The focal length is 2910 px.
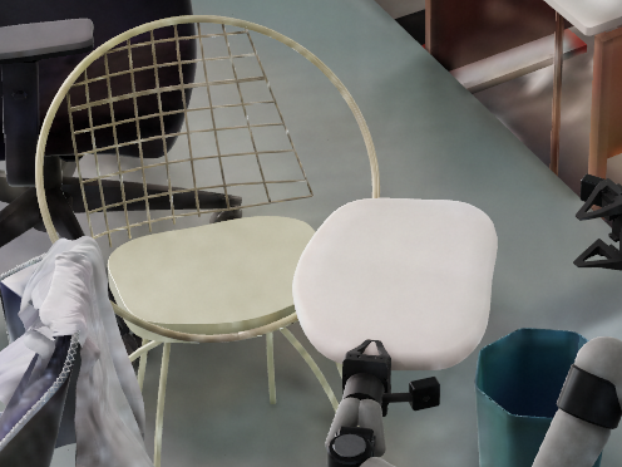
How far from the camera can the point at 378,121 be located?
228.00 inches

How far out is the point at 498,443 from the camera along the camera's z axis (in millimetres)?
4746

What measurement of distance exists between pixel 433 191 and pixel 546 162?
0.66 m

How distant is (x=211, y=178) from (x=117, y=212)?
20.4 cm

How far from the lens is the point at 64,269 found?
408.1 centimetres

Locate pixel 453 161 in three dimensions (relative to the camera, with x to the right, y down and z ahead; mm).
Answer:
(278, -141, 5681)

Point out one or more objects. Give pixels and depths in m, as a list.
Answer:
- yellow wire chair (237, 298): 4.655 m
- white garment (103, 403): 4.140 m
- white seat cushion (358, 281): 4.393 m

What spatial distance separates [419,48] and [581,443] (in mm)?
2215

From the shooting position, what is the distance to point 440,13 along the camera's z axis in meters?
5.95

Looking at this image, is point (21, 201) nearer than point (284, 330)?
No

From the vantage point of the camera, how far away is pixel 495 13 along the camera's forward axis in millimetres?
6034

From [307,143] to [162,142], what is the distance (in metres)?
0.77

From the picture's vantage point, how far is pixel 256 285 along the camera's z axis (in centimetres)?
467.9

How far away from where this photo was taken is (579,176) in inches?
242.92

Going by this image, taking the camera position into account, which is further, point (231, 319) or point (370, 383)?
point (231, 319)

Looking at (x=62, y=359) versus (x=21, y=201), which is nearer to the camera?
(x=62, y=359)

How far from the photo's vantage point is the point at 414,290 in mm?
4373

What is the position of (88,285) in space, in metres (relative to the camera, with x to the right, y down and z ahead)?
(-0.312, 0.073, 4.092)
